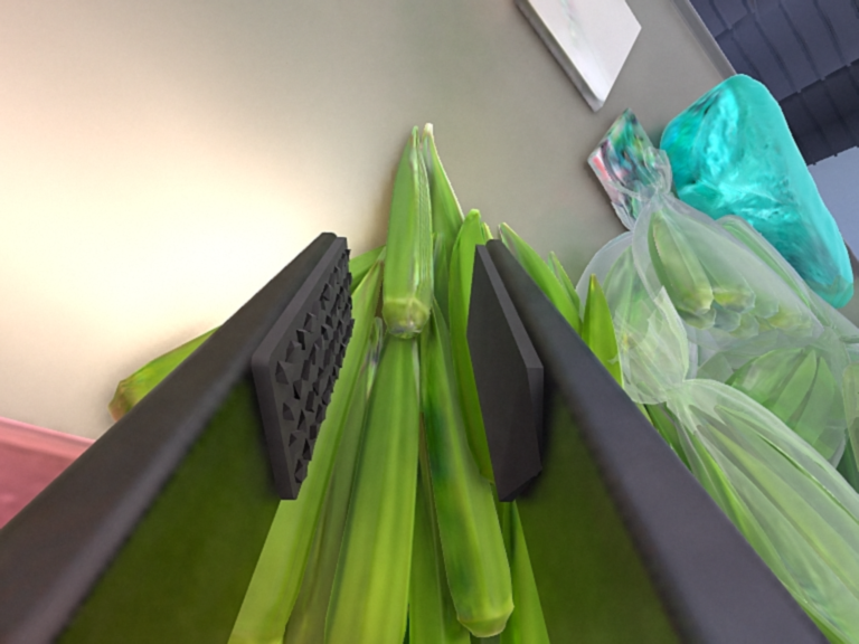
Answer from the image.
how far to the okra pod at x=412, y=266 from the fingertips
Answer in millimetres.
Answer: 72 mm
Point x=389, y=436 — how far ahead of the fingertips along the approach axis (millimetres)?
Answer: 17 mm
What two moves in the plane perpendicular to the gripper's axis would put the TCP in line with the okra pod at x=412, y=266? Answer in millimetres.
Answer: 2 mm to the left, then 20 mm down
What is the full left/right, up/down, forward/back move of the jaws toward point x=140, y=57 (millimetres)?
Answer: 117 mm to the left, then 59 mm up, then 112 mm forward
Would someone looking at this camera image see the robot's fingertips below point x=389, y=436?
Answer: No
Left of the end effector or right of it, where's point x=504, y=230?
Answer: Right
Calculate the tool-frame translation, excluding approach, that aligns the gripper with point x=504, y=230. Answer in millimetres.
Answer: 58 mm to the right, then 31 mm down
